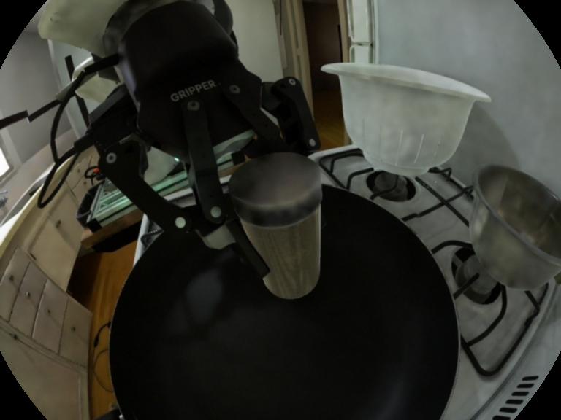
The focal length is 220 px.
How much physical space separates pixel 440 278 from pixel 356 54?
26.31 inches

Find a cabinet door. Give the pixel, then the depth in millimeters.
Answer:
(63, 255), 972 millimeters

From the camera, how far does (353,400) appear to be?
0.337 feet

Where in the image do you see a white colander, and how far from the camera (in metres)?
(379, 100), 0.224 metres

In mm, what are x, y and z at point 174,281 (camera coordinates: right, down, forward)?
(-108, 74, 195)

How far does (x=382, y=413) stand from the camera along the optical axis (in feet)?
0.287

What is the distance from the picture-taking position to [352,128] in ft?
0.980

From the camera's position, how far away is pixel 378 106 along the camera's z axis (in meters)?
0.231

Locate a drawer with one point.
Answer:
[58, 304]

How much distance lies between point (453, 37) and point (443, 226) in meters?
0.377

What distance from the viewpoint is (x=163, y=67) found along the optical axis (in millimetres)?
82

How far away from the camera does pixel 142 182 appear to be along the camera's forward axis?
0.282 ft

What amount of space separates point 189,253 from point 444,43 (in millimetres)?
578

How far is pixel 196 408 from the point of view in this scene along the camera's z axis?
0.113m

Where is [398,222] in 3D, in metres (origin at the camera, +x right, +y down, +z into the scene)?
(0.088, 0.010, 0.146)

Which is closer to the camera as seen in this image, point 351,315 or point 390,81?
point 351,315

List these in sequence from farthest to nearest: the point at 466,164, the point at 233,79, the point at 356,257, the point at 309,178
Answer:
the point at 466,164, the point at 356,257, the point at 233,79, the point at 309,178

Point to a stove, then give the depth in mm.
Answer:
(470, 353), 125 mm

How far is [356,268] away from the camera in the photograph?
0.171 metres

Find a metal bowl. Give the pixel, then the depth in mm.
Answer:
(521, 251), 100 mm

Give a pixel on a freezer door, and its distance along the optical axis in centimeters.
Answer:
[359, 34], 45.8 centimeters

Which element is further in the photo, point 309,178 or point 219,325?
point 219,325

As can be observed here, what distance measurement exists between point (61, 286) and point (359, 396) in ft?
5.752
